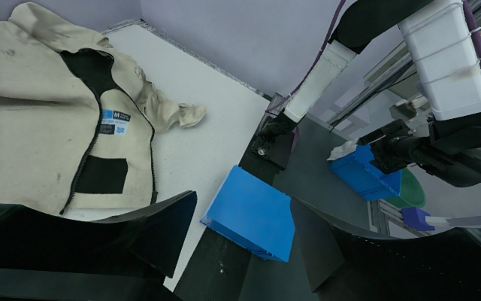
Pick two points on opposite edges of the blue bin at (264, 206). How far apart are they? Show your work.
Physical span: about 19.4 cm
Edge pixels: (216, 192), (292, 237)
Apparent span = sqrt((292 - 216)^2 + (237 - 192)^2) = 88 px
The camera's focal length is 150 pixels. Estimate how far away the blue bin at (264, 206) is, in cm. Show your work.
Distance = focal length * physical span / apparent span = 150 * 19.4 / 88 = 33.1 cm
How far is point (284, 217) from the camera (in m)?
0.355
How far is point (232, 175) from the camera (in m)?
0.364
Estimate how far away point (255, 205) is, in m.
0.347
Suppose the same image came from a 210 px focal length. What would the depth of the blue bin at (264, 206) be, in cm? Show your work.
Distance = focal length * physical span / apparent span = 210 * 19.4 / 88 = 46.3 cm
